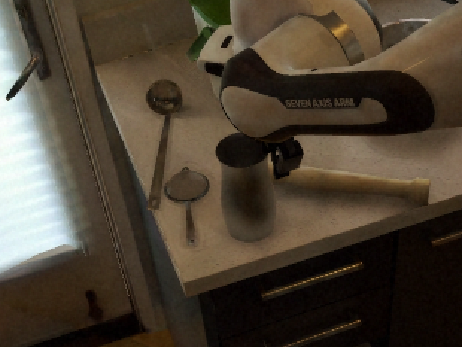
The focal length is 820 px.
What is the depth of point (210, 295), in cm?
133.2
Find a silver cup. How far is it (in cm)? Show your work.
Location: (248, 213)
Opposite edges: (220, 190), (272, 184)
Apparent size = sqrt((272 - 220)**2 + (190 - 184)**2) = 52 px
Actual size ~ 7.7 cm
Depth = focal length * actual size / apparent size = 820 * 7.7 / 52 = 121.4 cm
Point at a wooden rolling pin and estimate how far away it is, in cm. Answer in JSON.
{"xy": [382, 183], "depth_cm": 127.1}
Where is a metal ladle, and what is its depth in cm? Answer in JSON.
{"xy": [158, 93], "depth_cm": 153.1}
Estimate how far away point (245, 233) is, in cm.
125.6
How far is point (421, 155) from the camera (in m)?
1.346
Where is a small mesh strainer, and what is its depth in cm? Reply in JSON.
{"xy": [181, 188], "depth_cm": 135.8}
